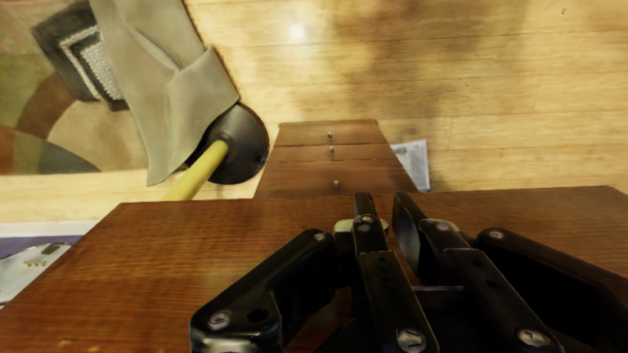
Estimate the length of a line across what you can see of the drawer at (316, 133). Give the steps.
True size ≈ 35.1 cm
Endpoints: (277, 135), (381, 131)
Size in pixels = √((381 - 277)² + (135 - 131)²) = 104 px
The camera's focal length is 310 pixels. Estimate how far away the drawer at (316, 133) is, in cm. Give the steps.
Depth = focal length · true size / size in pixels = 310 · 35.1 / 104 = 104.6 cm
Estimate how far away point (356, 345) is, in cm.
7.3
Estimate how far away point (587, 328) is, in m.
0.097
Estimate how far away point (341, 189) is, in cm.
67.9
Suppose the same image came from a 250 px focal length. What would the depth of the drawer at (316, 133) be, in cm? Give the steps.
Depth = focal length · true size / size in pixels = 250 · 35.1 / 104 = 84.4 cm
